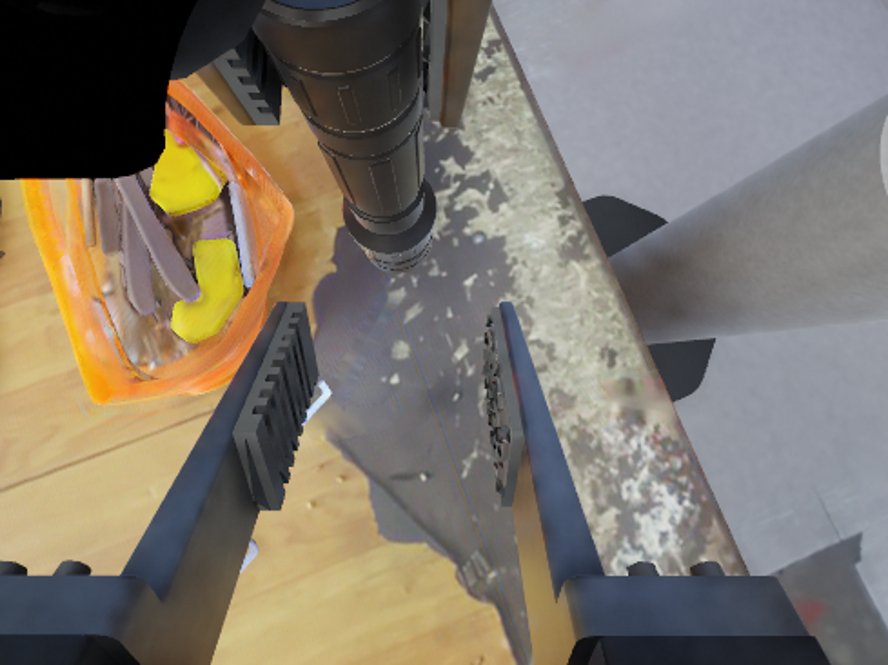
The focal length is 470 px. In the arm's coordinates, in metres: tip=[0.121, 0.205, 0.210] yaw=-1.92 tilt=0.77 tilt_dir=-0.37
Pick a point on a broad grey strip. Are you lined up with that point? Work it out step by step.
Broad grey strip: at (137, 275)
Where the gripper would land, going straight down: (413, 356)
Offset right in the image ≈ -0.155 m
Offset up in the image ≈ 0.045 m
Image right, in the arm's axes = (cos(yaw), sin(yaw)) = (cos(-1.92), sin(-1.92)) = (-0.342, -0.940)
Image up, in the arm's axes = (-sin(yaw), cos(yaw)) = (0.940, -0.342)
Move = offset right · image right + offset up · image up = -0.155 · (-0.342, -0.940) + 0.045 · (0.940, -0.342) = (0.095, 0.130) m
Target = tip + move = (0.121, 0.205) + (0.095, 0.130) = (0.216, 0.335) m
Distance to move = √(0.095² + 0.130²) = 0.161 m
Lined up (within 0.02 m)? 0.161 ≥ 0.02, so no
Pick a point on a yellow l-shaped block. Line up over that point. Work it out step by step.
Yellow l-shaped block: at (197, 320)
Where the gripper would land, going straight down: (413, 356)
Offset right in the image ≈ -0.116 m
Offset up in the image ≈ 0.018 m
Image right, in the arm's axes = (cos(yaw), sin(yaw)) = (cos(-1.92), sin(-1.92)) = (-0.342, -0.940)
Image up, in the arm's axes = (-sin(yaw), cos(yaw)) = (0.940, -0.342)
Move = offset right · image right + offset up · image up = -0.116 · (-0.342, -0.940) + 0.018 · (0.940, -0.342) = (0.057, 0.103) m
Target = tip + move = (0.121, 0.205) + (0.057, 0.103) = (0.178, 0.308) m
Distance to move = √(0.057² + 0.103²) = 0.118 m
Lined up before the move (within 0.02 m)? 0.118 ≥ 0.02, so no
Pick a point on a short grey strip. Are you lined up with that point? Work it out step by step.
Short grey strip: at (104, 186)
Where the gripper would land, going straight down: (413, 356)
Offset right in the image ≈ -0.179 m
Offset up in the image ≈ 0.098 m
Image right, in the arm's axes = (cos(yaw), sin(yaw)) = (cos(-1.92), sin(-1.92)) = (-0.342, -0.940)
Image up, in the arm's axes = (-sin(yaw), cos(yaw)) = (0.940, -0.342)
Move = offset right · image right + offset up · image up = -0.179 · (-0.342, -0.940) + 0.098 · (0.940, -0.342) = (0.153, 0.135) m
Target = tip + move = (0.121, 0.205) + (0.153, 0.135) = (0.274, 0.340) m
Distance to move = √(0.153² + 0.135²) = 0.204 m
Lined up (within 0.02 m)? 0.204 ≥ 0.02, so no
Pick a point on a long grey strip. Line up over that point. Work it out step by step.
Long grey strip: at (166, 249)
Where the gripper would land, going straight down: (413, 356)
Offset right in the image ≈ -0.137 m
Offset up in the image ≈ 0.058 m
Image right, in the arm's axes = (cos(yaw), sin(yaw)) = (cos(-1.92), sin(-1.92)) = (-0.342, -0.940)
Image up, in the arm's axes = (-sin(yaw), cos(yaw)) = (0.940, -0.342)
Move = offset right · image right + offset up · image up = -0.137 · (-0.342, -0.940) + 0.058 · (0.940, -0.342) = (0.101, 0.109) m
Target = tip + move = (0.121, 0.205) + (0.101, 0.109) = (0.222, 0.314) m
Distance to move = √(0.101² + 0.109²) = 0.149 m
Lined up before the move (within 0.02 m)? 0.149 ≥ 0.02, so no
